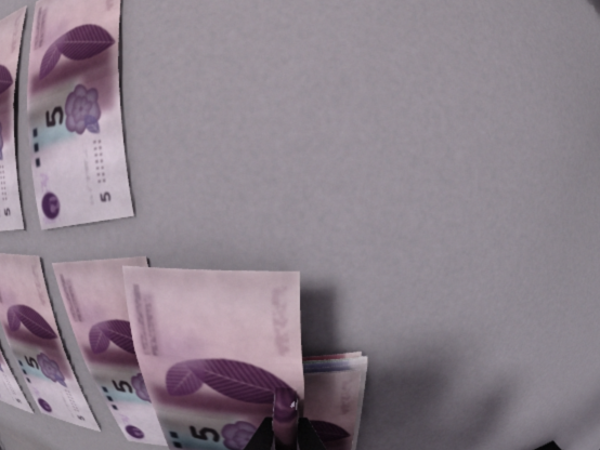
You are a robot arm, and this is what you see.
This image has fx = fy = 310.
<question>How much distance separates the camera from the spot at column 264, row 210? Use metres.</question>
<answer>around 0.131 m</answer>
<question>Between the purple banknote at column 67, row 183 and the spot at column 520, row 388, what's closest to the camera?</question>
<answer>the purple banknote at column 67, row 183</answer>
<question>Find the real distance, not the image one, between the purple banknote at column 67, row 183 and the spot at column 386, row 358. Use metres.</question>
<answer>around 0.188 m</answer>
<question>what is distance between the spot at column 35, row 135 and the spot at column 520, row 388
Use metres.</question>
<answer>around 0.356 m</answer>
<question>Which one is closer to the lens, the spot at column 448, row 440 or the spot at column 331, row 198, in this image?</question>
<answer>the spot at column 331, row 198</answer>
<question>Tell me if the spot at column 386, row 358 is beyond 0.07 m from the camera.</question>
<answer>yes</answer>
<question>what depth is the spot at column 444, row 274 at
Use metres.</question>
<answer>around 0.143 m</answer>
